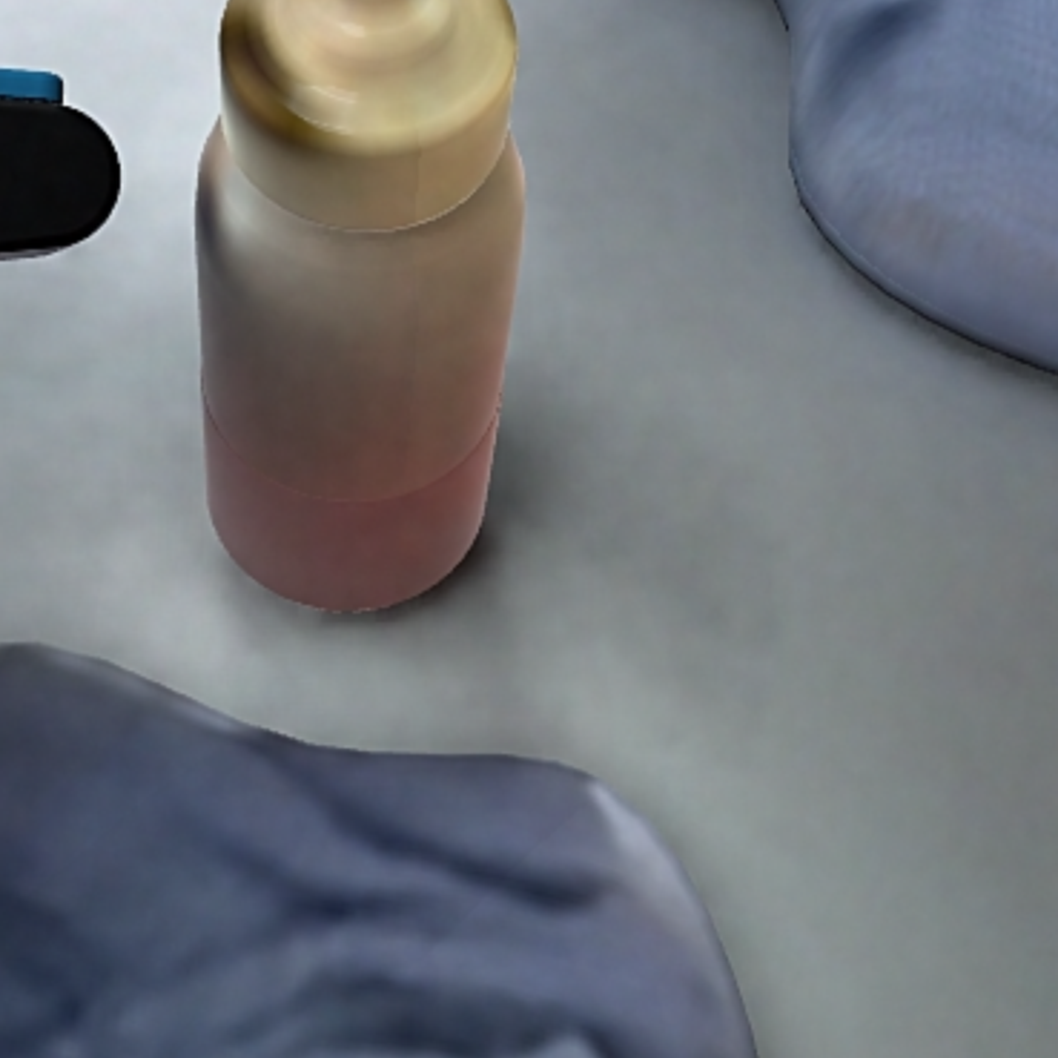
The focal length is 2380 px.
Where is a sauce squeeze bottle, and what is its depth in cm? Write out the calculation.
Pixel: (359, 417)
Edge pixels: (201, 359), (504, 371)
Span in pixels = √((504 − 201)² + (371 − 359)²) = 303 px
Physical span ≈ 4.0 cm
Depth = focal length × physical span / span in pixels = 2380 × 4.0 / 303 = 31.4 cm
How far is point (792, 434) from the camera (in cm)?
37.3
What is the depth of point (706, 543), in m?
0.362
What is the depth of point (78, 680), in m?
0.335
